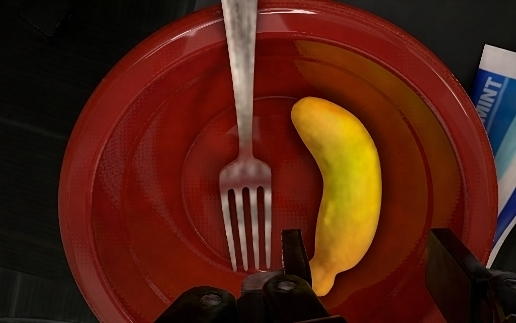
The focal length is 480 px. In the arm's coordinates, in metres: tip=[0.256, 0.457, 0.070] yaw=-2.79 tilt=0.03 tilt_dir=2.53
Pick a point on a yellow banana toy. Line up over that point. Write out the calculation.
Yellow banana toy: pixel (352, 200)
Going straight down, the gripper lands at: (340, 203)
Gap right in the picture ≈ 0.005 m
Gap up in the picture ≈ 0.002 m
Picture right, in the arm's axes = (cos(yaw), sin(yaw)) = (cos(-2.79), sin(-2.79)) = (-0.939, -0.344)
Picture up, in the arm's axes = (-sin(yaw), cos(yaw)) = (0.344, -0.939)
Move = gap right × picture right + gap up × picture up = 0.005 × (-0.939, -0.344) + 0.002 × (0.344, -0.939) = (-0.004, -0.004) m
New position = tip + move = (0.256, 0.457) + (-0.004, -0.004) = (0.252, 0.453) m
Length of the move = √((-0.004)² + (-0.004)²) = 0.006 m
Lined up to begin with (within 0.02 m)? 0.006 < 0.02, so yes
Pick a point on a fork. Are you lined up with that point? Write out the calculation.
Fork: pixel (241, 52)
Going straight down, the gripper lands at: (340, 203)
Gap right in the picture ≈ -0.041 m
Gap up in the picture ≈ 0.067 m
Picture right, in the arm's axes = (cos(yaw), sin(yaw)) = (cos(-2.79), sin(-2.79)) = (-0.939, -0.344)
Picture up, in the arm's axes = (-sin(yaw), cos(yaw)) = (0.344, -0.939)
Move = gap right × picture right + gap up × picture up = -0.041 × (-0.939, -0.344) + 0.067 × (0.344, -0.939) = (0.062, -0.049) m
New position = tip + move = (0.256, 0.457) + (0.062, -0.049) = (0.318, 0.408) m
Length of the move = √(0.062² + (-0.049)²) = 0.079 m
Lined up (within 0.02 m)? 0.079 ≥ 0.02, so no
